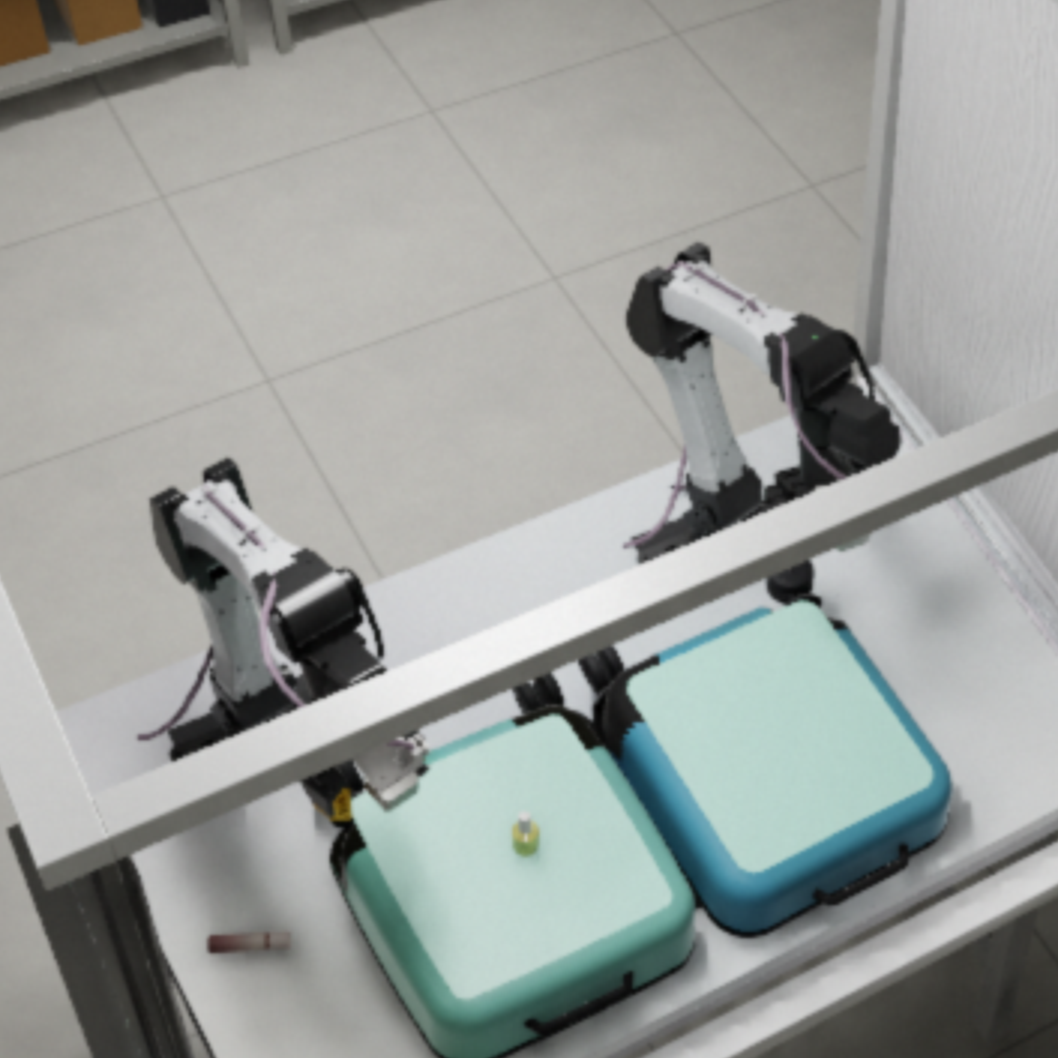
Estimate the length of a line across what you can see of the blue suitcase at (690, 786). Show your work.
Actual size ≈ 66.0 cm
Edges: (365, 938), (895, 692)
Size in the image = sqrt((895 - 365)^2 + (938 - 692)^2) = 584 px
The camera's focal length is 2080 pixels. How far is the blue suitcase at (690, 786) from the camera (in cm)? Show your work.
Distance from the camera = focal length * actual size / size in the image = 2080 * 66.0 / 584 = 235.1 cm
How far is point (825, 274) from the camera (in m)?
4.19
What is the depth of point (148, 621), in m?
3.54
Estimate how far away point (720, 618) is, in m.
2.63
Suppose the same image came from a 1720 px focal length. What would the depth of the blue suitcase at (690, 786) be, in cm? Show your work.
Distance from the camera = focal length * actual size / size in the image = 1720 * 66.0 / 584 = 194.4 cm
